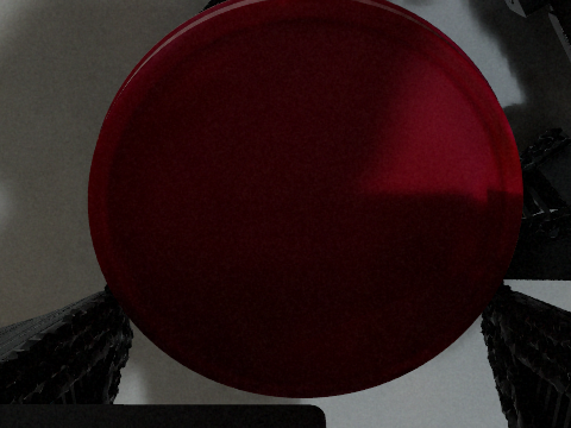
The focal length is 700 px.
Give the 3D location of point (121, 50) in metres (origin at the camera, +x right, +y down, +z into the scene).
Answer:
(-0.053, -0.053, 0.228)

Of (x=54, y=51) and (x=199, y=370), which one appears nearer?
(x=199, y=370)

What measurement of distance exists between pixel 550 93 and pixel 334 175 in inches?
4.62

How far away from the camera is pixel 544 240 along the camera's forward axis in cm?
17.9

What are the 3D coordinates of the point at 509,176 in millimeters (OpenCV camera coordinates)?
(49, -8, 151)

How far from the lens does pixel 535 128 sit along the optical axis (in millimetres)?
238

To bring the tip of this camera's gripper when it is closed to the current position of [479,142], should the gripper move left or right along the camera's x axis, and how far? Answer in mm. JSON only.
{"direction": "right", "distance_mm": 36}

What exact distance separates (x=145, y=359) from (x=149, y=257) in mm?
127

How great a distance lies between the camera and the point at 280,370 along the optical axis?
17.2cm

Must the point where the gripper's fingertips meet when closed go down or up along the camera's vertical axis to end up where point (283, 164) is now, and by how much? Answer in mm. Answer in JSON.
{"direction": "up", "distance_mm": 35}

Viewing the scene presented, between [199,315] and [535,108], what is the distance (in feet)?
0.459

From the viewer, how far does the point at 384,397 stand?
0.283 meters

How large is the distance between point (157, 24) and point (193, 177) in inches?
3.64

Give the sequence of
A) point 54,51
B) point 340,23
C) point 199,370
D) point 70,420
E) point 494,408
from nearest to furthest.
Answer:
point 70,420 → point 340,23 → point 199,370 → point 54,51 → point 494,408

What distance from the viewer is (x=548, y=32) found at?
8.87 inches

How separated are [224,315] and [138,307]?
0.066 ft

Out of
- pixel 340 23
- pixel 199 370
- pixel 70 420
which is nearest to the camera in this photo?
pixel 70 420

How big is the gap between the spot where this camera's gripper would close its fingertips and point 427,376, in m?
0.119

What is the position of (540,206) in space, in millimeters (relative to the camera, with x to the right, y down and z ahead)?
(73, -2, 198)

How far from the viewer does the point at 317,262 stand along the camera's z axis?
160 mm

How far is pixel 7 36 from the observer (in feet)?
0.741

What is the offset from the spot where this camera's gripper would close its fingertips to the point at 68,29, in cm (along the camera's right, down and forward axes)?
(-7.6, -8.4, 4.6)

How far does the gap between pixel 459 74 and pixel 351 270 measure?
0.050m

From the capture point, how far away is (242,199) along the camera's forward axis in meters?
0.154

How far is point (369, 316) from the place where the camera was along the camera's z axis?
0.545 ft

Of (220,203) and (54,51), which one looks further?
(54,51)

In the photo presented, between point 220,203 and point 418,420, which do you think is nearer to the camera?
point 220,203
